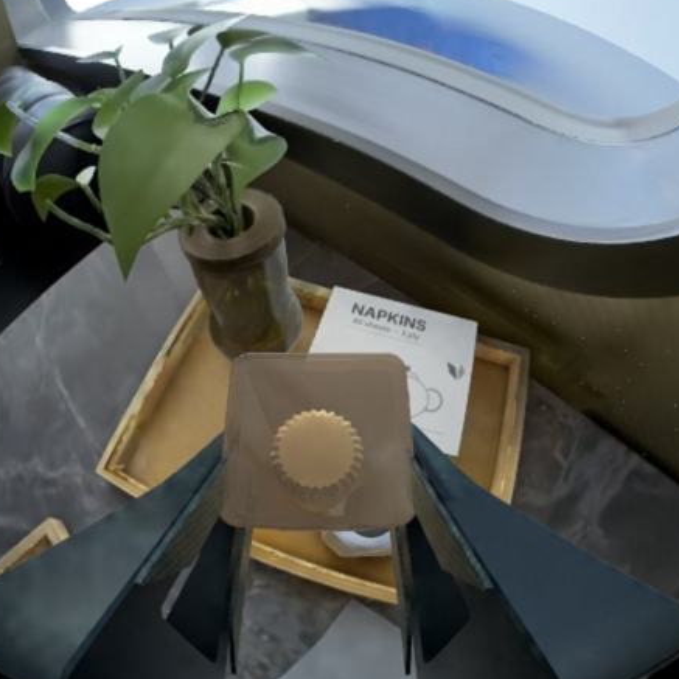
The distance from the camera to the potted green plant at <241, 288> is 21.6 cm.
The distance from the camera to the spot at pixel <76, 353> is 29.9 cm.
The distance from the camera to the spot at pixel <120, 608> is 3.2 cm.
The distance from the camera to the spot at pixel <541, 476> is 26.7 cm.
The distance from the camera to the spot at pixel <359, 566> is 23.1 cm.
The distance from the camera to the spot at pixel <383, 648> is 20.5 cm.
